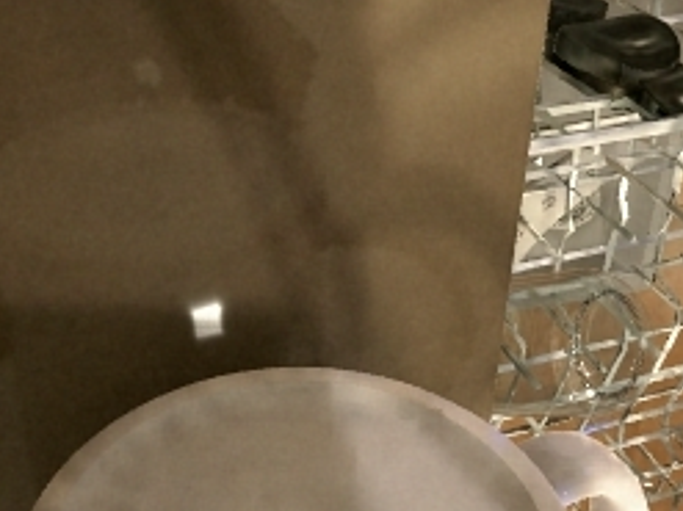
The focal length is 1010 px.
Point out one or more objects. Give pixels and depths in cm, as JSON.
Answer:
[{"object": "dishwasher rack", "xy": [673, 109], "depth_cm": 41.2}]

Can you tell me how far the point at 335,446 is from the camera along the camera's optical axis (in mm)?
166

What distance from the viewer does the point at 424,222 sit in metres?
0.202

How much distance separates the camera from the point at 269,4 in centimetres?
16.7

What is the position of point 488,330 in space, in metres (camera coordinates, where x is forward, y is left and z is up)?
(0.223, -0.032, -0.016)

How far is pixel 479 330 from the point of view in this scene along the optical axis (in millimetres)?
222

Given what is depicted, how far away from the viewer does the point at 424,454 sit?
6.50 inches

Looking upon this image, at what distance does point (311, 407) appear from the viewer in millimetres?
174

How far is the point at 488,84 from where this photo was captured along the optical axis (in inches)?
7.46

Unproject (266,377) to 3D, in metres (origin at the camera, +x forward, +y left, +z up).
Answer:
(0.178, 0.013, -0.021)

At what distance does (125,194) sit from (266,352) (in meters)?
0.048

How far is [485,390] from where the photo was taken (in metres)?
0.233
